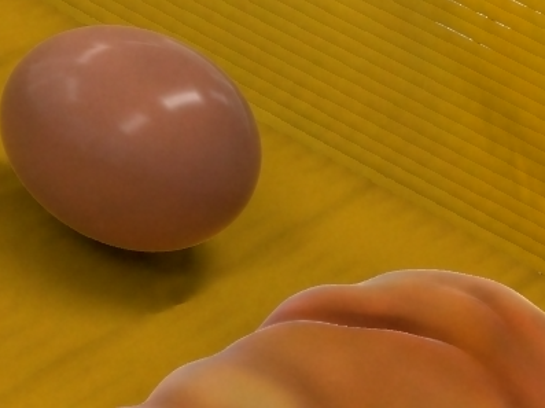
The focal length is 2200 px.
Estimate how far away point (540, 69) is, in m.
0.492
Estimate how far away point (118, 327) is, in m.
0.435
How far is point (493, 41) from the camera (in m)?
0.497
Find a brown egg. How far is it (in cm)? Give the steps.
Location: (132, 102)
Edge pixels: (1, 94), (257, 180)
Apparent size = sqrt((257 - 1)**2 + (180 - 94)**2) = 270 px
Real size ~ 5.6 cm
Depth = focal length * real size / apparent size = 2200 * 5.6 / 270 = 45.6 cm
